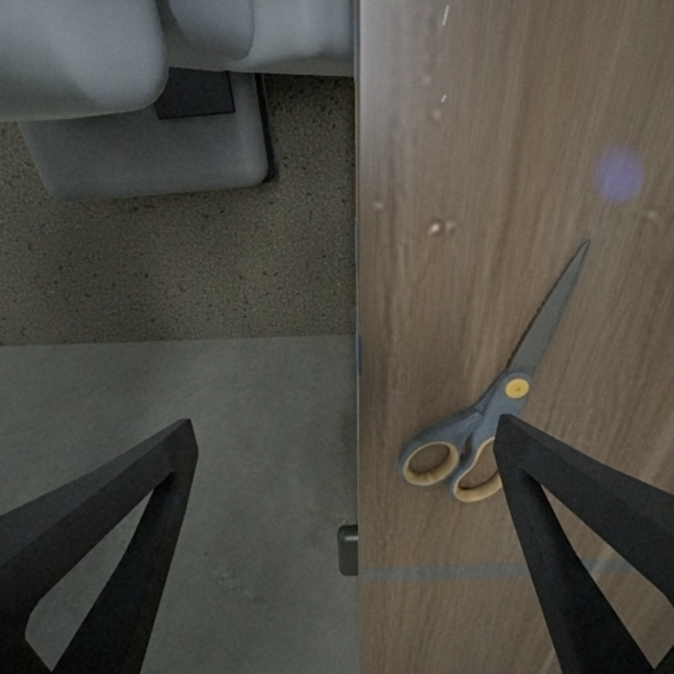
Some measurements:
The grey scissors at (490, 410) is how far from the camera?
about 25.1 centimeters

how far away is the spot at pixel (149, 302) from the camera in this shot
about 115.4 centimeters

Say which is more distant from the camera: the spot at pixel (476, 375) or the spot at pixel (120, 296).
the spot at pixel (120, 296)

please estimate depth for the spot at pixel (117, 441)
about 84.2 centimeters

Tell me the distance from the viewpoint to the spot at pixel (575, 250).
about 21.1 centimeters

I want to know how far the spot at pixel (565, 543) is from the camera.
about 9.3 centimeters

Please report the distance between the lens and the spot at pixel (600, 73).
about 17.1 centimeters

